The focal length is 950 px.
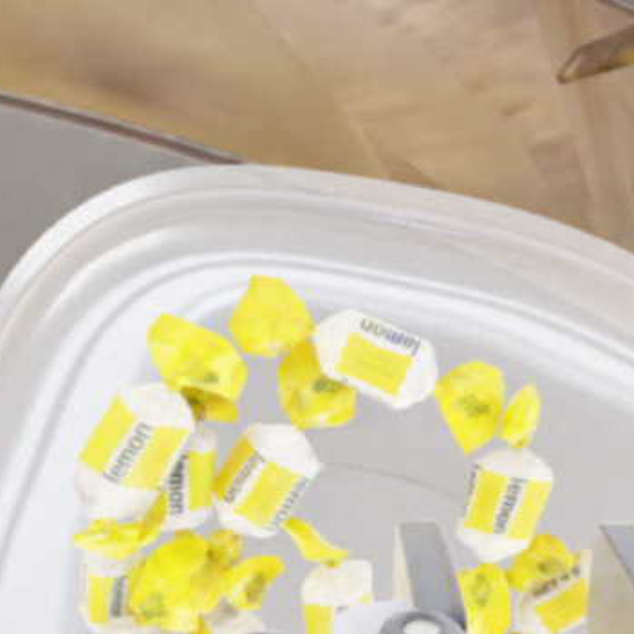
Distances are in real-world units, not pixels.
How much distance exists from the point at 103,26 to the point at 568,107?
427mm

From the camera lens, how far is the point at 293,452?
0.19 m

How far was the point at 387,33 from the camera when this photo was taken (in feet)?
2.98

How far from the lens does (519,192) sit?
0.93m

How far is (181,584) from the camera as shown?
7.75 inches

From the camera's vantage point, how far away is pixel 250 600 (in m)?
0.20

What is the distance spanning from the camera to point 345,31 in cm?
90.9

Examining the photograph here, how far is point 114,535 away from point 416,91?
781mm

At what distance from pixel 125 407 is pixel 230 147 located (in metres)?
0.77

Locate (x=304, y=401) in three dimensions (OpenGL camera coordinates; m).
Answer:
(-0.002, -0.018, -0.197)

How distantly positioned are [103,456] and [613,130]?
0.82 metres

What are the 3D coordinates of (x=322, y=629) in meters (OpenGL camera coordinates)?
(0.001, -0.069, -0.203)

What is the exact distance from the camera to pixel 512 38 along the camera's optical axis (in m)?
0.90

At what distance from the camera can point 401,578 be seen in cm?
15.0

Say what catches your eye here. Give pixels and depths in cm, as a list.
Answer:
- sweet [490, 519]: 19.3 cm
